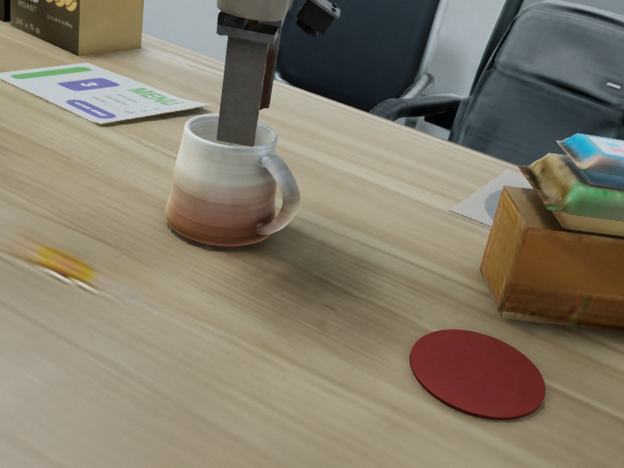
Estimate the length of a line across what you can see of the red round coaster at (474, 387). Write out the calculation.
Physical size ~ 9.1 cm
Edges: (410, 352), (544, 397)
Apparent size = sqrt((544 - 410)**2 + (397 - 352)**2) = 141 px
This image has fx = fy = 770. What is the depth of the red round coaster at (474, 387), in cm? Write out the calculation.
Depth = focal length * physical size / apparent size = 770 * 9.1 / 141 = 49.7 cm
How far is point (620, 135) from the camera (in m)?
1.370
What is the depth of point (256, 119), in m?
0.541
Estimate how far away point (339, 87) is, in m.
1.948
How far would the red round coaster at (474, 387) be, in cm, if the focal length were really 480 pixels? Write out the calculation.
Depth = focal length * physical size / apparent size = 480 * 9.1 / 141 = 31.0 cm
